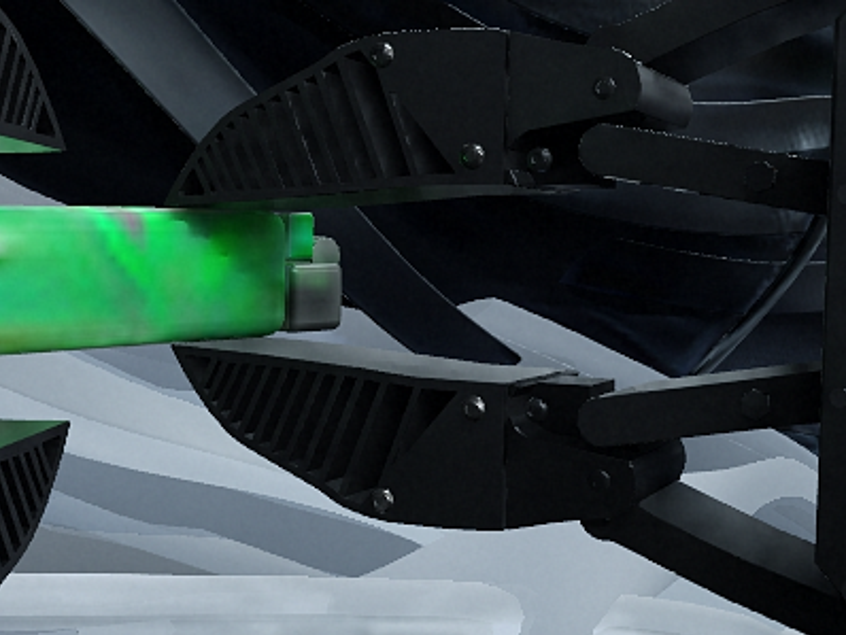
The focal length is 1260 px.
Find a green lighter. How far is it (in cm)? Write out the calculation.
Location: (171, 275)
Opposite edges: (123, 208), (123, 346)
Size in the image = 346 - 208 = 138 px
Physical size ≈ 2.2 cm
Depth = focal length · physical size / size in the image = 1260 · 2.2 / 138 = 20.1 cm
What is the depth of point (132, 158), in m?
0.311
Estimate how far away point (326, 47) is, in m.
0.312
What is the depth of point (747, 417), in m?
0.170
